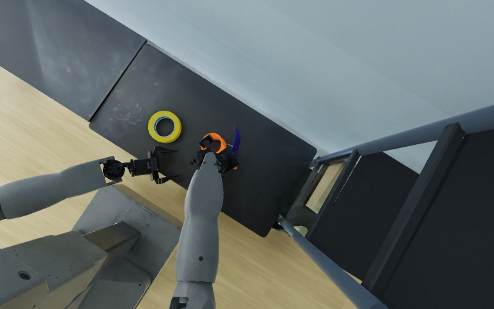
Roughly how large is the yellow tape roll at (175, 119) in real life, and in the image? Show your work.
Real size ~ 12.3 cm
Opposite edges: (147, 126), (181, 126)
Apparent size = 181 - 147 = 34 px
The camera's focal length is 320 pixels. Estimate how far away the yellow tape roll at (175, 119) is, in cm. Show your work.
Depth = focal length * real size / apparent size = 320 * 12.3 / 34 = 115.8 cm
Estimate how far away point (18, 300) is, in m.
0.66
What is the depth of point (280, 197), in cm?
122.6
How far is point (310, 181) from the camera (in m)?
1.18
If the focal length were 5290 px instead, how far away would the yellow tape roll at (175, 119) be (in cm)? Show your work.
Depth = focal length * real size / apparent size = 5290 * 12.3 / 34 = 1913.7 cm
